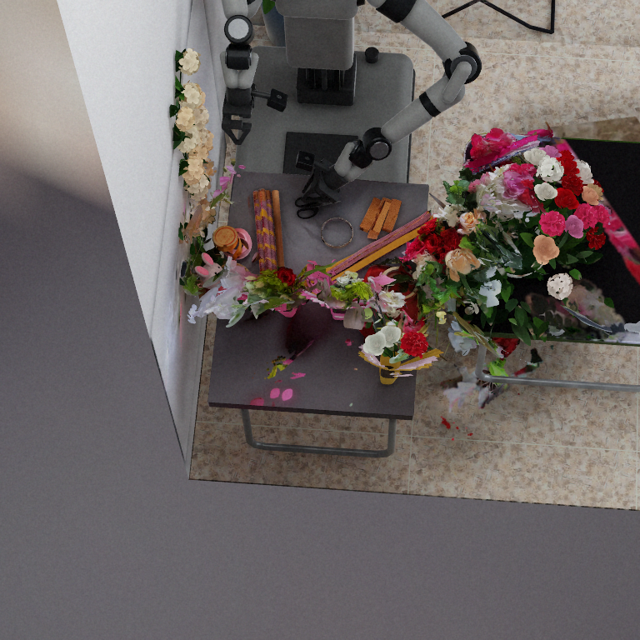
(1) How much distance separates the camera from the pink wrapped flower bouquet seen at (282,297)? Tell me briefly.
Solution: About 13.8 feet.
(2) If I'm looking through this camera, how far away is the pink flowers seen at (497,141)? Tell me briefly.
Solution: Close to 15.0 feet.
(3) So how far away from us is the surface at (389,332) in this picture? Tell me briefly.
Solution: Estimated at 13.7 feet.
(4) Depth estimate for the yellow wrapped bouquet seen at (409,343), please. Tell me briefly.
Solution: Around 13.6 feet.
(5) closer one? the surface at (275,87) / the surface at (277,276)
Tell me briefly.
Solution: The surface at (277,276), it seems.
(6) Estimate the true distance between the pink flowers seen at (497,141) and the pink wrapped flower bouquet seen at (282,297). Answer in a sentence.
Solution: My estimate is 2.5 feet.
(7) Under 6.9 feet from the camera, the peach blossom spray seen at (193,133)?
Solution: no
